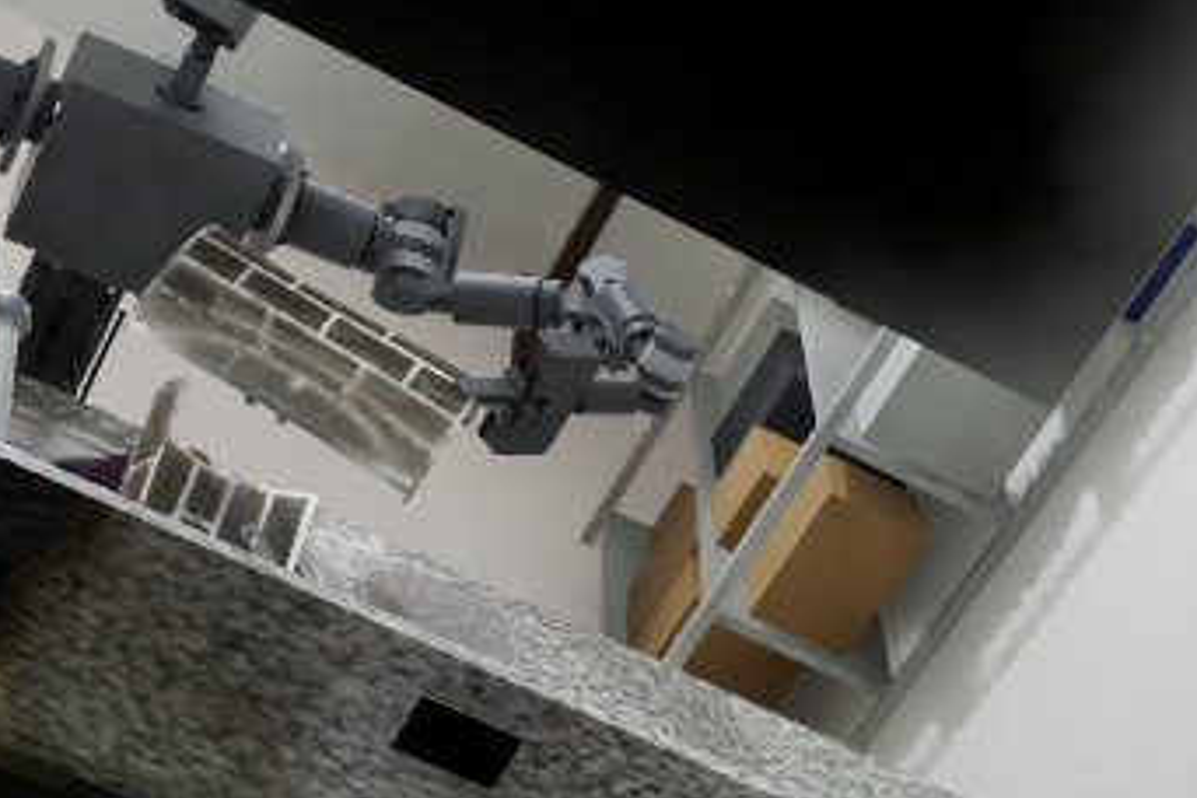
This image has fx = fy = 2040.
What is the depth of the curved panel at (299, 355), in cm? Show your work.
Physical size: about 37.4 cm
Endpoints: (161, 270), (445, 444)
Apparent size = sqrt((445 - 161)^2 + (444 - 270)^2) = 333 px
Depth = focal length * physical size / apparent size = 2040 * 37.4 / 333 = 229.1 cm
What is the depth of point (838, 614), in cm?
379.4
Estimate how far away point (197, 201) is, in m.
2.696
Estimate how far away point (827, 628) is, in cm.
380.8
